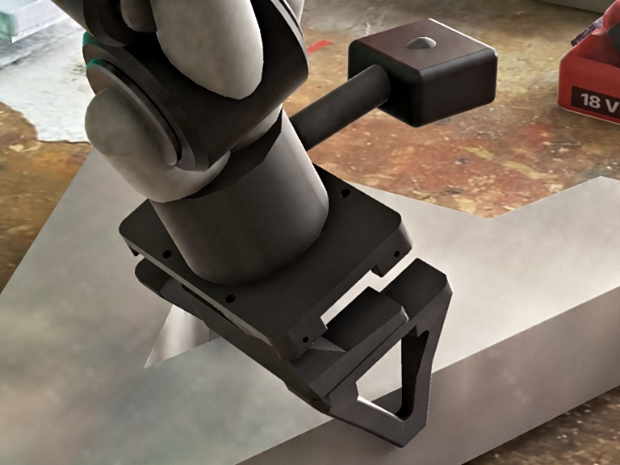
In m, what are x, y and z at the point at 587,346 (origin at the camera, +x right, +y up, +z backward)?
(0.113, -0.047, -0.812)

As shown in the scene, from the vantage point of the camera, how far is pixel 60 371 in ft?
2.508

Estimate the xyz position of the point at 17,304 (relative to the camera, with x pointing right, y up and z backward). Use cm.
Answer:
(-11.9, -2.9, -80.8)

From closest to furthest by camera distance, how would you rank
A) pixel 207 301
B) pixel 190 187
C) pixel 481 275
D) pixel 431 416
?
pixel 190 187 → pixel 207 301 → pixel 431 416 → pixel 481 275

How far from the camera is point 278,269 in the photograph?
69.9 cm

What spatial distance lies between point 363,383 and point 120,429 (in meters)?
0.094

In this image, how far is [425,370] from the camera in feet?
2.427

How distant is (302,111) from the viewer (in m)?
0.715

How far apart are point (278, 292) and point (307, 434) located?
0.064 meters

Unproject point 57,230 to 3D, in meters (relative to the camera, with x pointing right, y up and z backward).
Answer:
(-0.109, 0.001, -0.861)

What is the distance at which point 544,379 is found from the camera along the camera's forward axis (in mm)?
803

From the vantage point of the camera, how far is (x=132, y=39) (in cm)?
59.6

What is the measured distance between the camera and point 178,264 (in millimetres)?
721

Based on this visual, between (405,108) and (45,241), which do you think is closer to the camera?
(405,108)

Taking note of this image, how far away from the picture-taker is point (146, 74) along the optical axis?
602mm

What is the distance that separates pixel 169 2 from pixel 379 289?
0.264m

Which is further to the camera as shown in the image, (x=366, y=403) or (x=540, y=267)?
(x=540, y=267)

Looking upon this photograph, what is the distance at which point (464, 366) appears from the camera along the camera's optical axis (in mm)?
768

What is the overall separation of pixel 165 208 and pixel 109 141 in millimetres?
70

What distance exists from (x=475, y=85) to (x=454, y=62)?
0.014 m

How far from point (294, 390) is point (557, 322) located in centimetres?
14.3

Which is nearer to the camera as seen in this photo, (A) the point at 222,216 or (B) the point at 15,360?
(A) the point at 222,216

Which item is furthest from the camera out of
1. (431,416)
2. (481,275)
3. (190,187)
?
(481,275)
